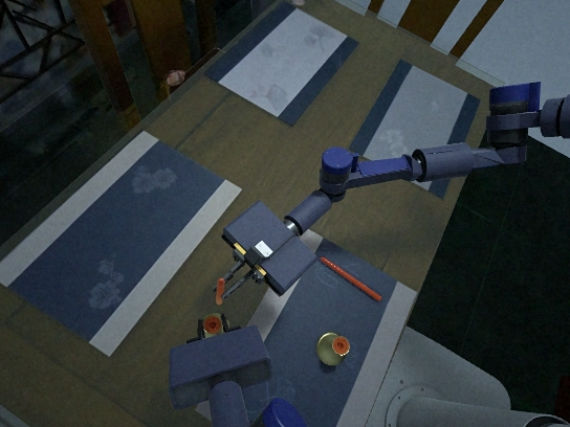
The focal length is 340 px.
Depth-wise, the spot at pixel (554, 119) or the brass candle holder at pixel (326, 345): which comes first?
The spot at pixel (554, 119)
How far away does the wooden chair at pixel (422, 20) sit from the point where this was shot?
64.9 inches
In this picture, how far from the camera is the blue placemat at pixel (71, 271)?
27.9 inches
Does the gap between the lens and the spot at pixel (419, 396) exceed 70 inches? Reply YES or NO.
NO
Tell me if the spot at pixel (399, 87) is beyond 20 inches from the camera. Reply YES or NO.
YES
